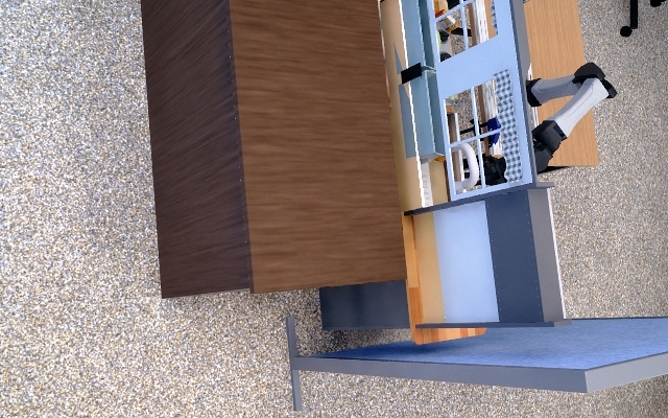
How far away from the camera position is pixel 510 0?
181.7cm

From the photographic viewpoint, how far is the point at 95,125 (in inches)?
89.56

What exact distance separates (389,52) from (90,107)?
0.941 m

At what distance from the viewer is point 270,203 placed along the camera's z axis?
179.6cm

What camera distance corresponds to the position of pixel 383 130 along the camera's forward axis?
6.618 feet

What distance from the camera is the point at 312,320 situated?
258.9cm

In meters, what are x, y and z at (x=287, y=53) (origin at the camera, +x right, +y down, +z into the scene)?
(-0.119, -0.398, 1.885)

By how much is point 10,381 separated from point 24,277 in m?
0.292

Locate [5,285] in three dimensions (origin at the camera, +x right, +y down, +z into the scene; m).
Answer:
(-0.928, 0.217, 2.073)

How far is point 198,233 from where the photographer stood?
2.039 metres

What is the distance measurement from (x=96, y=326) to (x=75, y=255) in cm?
22.1

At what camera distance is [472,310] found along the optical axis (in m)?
2.008

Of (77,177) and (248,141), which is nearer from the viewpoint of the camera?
(248,141)

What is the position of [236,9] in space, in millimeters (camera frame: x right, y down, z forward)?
(-243, -494, 1822)

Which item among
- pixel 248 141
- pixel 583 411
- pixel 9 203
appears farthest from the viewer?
pixel 583 411

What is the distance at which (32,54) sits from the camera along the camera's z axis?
2204 mm

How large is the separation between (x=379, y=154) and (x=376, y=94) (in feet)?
0.550

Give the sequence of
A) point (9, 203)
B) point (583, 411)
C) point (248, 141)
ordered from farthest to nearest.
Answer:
point (583, 411), point (9, 203), point (248, 141)

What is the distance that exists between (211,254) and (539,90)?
1.150m

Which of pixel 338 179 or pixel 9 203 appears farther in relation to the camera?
pixel 9 203

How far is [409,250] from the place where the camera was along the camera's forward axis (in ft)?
7.194

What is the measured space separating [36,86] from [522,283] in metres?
1.515

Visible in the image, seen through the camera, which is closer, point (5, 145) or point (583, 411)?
point (5, 145)
